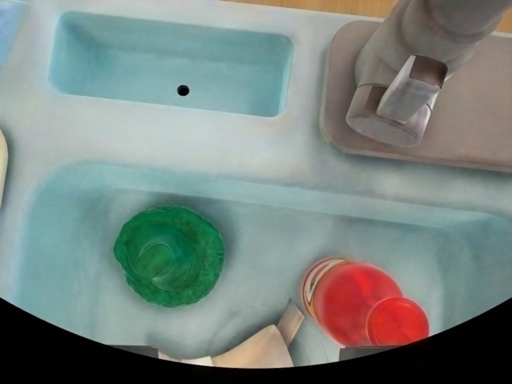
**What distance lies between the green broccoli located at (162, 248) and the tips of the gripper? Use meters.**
Something like 0.088 meters.

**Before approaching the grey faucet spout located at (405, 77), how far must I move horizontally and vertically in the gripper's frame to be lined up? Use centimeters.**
Aligning the claw with the grey faucet spout located at (405, 77) in gripper coordinates takes 3.7 centimeters to the right and 6.3 centimeters up.

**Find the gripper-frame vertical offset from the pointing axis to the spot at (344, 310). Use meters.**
In gripper coordinates, the vertical correction needed to align with the spot at (344, 310) is 0.020 meters down.

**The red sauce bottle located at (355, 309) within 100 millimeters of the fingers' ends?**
Yes

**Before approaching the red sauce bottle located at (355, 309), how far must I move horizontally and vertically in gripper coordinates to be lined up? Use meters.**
Move 0.035 meters to the right and 0.016 meters down.

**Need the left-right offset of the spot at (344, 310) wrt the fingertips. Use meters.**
Probably 0.032 meters to the right.

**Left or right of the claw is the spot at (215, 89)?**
Easy: left.

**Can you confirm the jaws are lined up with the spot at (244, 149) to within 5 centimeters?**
Yes

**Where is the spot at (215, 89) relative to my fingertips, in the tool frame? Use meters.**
In the tool frame, the offset from the fingertips to the spot at (215, 89) is 0.017 meters to the left, 0.034 meters up and 0.140 meters forward.

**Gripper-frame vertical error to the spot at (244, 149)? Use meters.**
The TCP, moving up or down in gripper coordinates to center on the spot at (244, 149), needs to go 0.022 meters up.

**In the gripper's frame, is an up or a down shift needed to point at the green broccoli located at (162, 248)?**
To aim directly at the green broccoli located at (162, 248), the end effector must shift, in its own frame, down.

